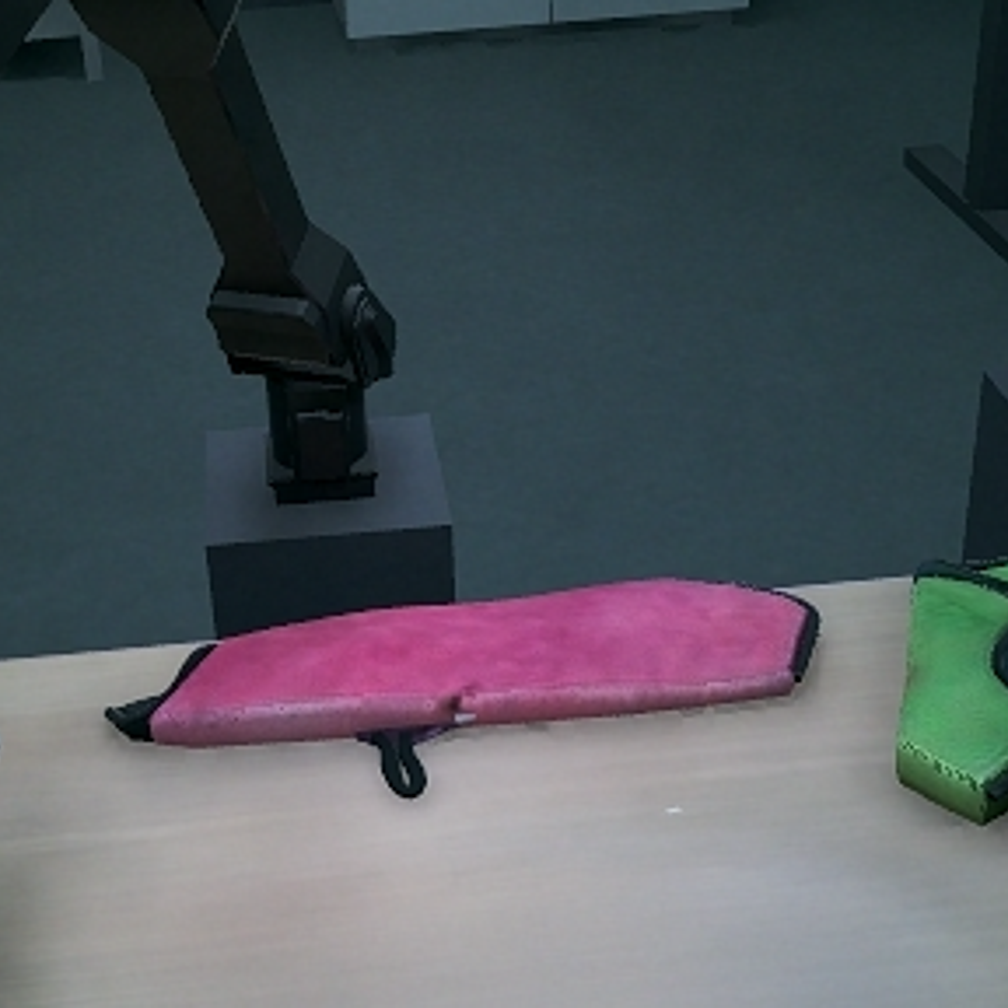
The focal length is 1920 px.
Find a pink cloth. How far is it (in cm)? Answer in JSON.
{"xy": [726, 652], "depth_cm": 93.7}
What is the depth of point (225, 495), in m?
1.130
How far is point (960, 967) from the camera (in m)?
0.770
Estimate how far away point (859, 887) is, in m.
0.813
